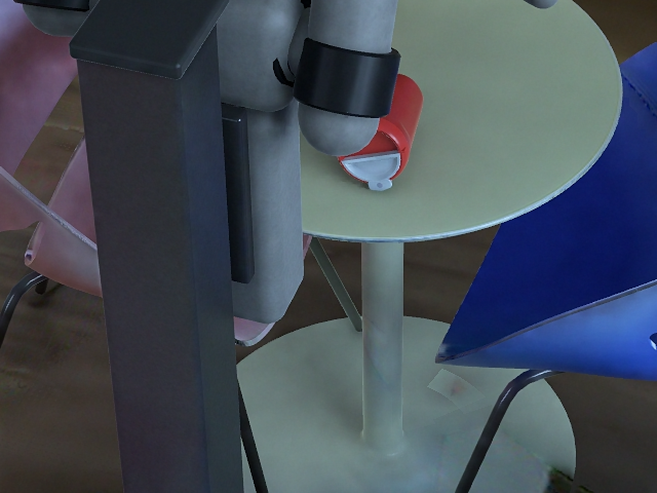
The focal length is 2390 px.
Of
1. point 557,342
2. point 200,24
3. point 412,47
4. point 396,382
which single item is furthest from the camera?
point 396,382

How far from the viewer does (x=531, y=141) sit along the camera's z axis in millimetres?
2898

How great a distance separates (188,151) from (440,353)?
858mm

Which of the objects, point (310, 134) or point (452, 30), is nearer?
point (310, 134)

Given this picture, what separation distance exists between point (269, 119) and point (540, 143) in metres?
0.63

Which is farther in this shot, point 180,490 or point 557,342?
point 557,342

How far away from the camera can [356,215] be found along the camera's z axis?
2.80 meters

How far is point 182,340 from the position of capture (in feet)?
7.80

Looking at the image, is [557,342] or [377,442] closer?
[557,342]

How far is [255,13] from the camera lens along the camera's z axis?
227.2 centimetres

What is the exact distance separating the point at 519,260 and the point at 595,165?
0.621ft

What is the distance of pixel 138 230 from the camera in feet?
7.53

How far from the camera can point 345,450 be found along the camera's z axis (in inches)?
134.59

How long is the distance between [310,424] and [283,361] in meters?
0.14

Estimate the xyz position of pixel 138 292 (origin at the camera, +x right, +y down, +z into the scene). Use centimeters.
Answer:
(-18.7, 4.5, 235.3)

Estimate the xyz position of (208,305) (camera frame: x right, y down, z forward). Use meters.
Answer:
(-0.119, 0.059, 2.382)

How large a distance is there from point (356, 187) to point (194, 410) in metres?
0.49

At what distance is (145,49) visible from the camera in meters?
2.15

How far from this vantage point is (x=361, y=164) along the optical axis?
9.259 feet

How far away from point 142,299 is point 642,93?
3.626 ft

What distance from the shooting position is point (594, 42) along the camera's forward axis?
304.2cm

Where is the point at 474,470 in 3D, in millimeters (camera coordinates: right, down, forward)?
(192, 294, 3139)

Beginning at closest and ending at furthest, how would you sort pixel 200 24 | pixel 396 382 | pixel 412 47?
pixel 200 24
pixel 412 47
pixel 396 382
